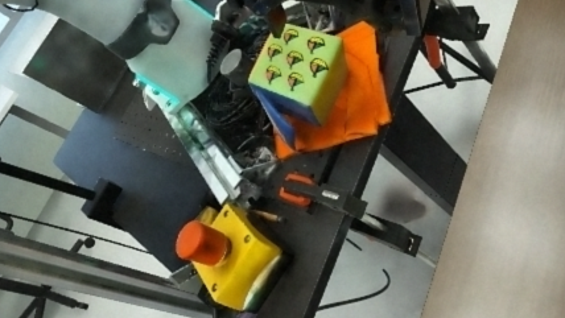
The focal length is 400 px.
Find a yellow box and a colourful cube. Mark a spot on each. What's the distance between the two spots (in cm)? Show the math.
Yellow box: pixel (243, 248), depth ≈ 38.4 cm
Colourful cube: pixel (288, 66), depth ≈ 39.5 cm
Difference across the image ≈ 18.3 cm
Depth difference = 39.5 - 38.4 = 1.1 cm
Distance = sqrt(difference across the image^2 + depth difference^2) = sqrt(18.3^2 + 1.1^2) = 18.3 cm
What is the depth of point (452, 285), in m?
0.334
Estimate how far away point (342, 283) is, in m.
1.119
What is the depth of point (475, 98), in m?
1.125
